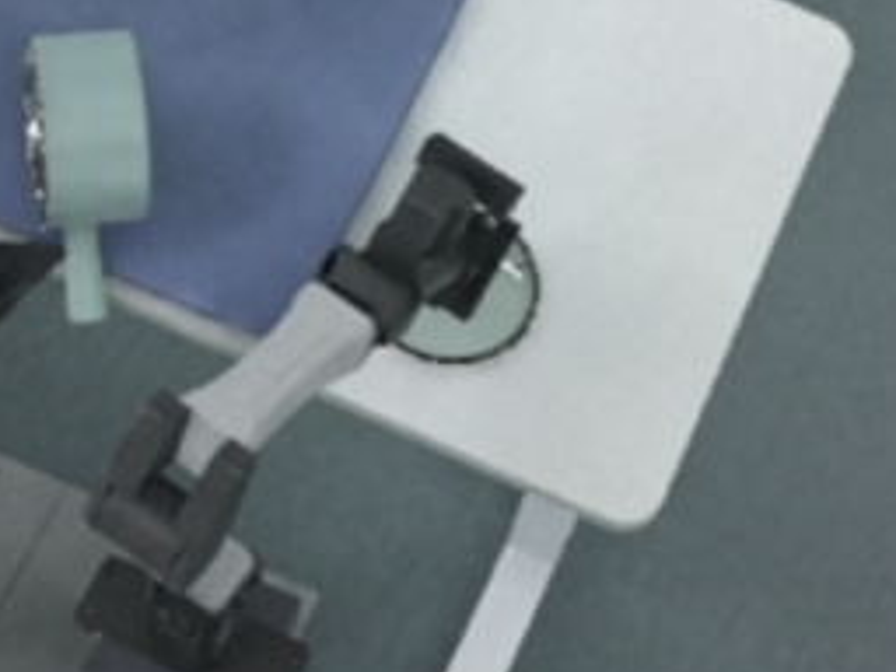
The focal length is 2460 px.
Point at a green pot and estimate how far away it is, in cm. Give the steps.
Position in the image: (71, 152)
Edges: (78, 35), (104, 317)
Span in the image = √((104 - 78)² + (317 - 35)²) = 283 px
True span ≈ 25.2 cm
Depth = focal length · true span / span in the image = 2460 · 25.2 / 283 = 219.1 cm
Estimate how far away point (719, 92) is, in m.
2.410
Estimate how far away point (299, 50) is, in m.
2.333
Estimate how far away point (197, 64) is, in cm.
230.5
